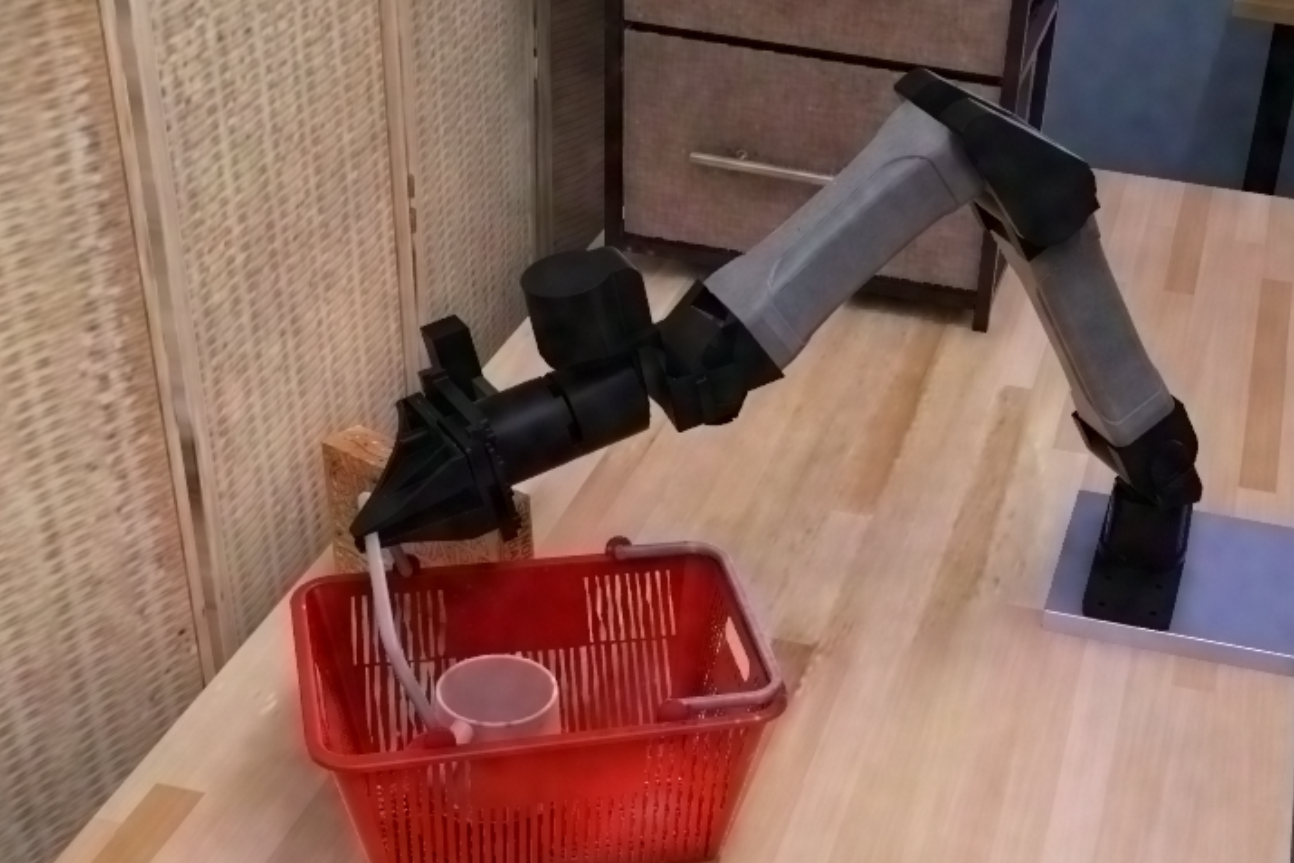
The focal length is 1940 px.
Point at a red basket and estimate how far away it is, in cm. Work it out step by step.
Position in the image: (542, 775)
Edge pixels: (304, 727), (779, 667)
Size in the image = √((779 - 304)² + (727 - 667)²) = 479 px
True size ≈ 28.2 cm
Distance from the camera = focal length · true size / size in the image = 1940 · 28.2 / 479 = 114.2 cm
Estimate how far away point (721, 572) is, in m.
1.281
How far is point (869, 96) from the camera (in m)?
1.824
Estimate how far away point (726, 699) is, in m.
1.152
